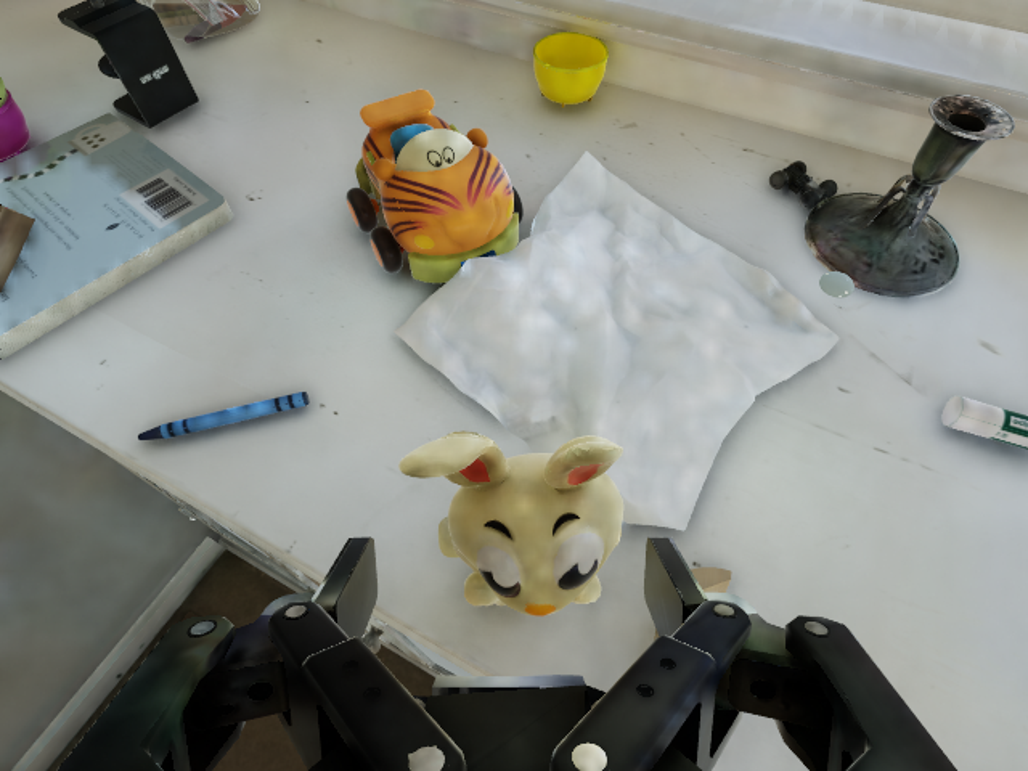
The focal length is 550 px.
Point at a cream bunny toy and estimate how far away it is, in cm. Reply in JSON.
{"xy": [495, 524], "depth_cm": 16.7}
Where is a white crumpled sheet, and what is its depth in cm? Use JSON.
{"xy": [538, 320], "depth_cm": 31.0}
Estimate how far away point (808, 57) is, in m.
0.366
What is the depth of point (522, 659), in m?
0.232
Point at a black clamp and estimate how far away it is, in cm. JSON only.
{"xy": [145, 40], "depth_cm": 40.3}
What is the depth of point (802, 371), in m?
0.310
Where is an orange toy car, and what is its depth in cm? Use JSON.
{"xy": [421, 161], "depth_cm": 31.1}
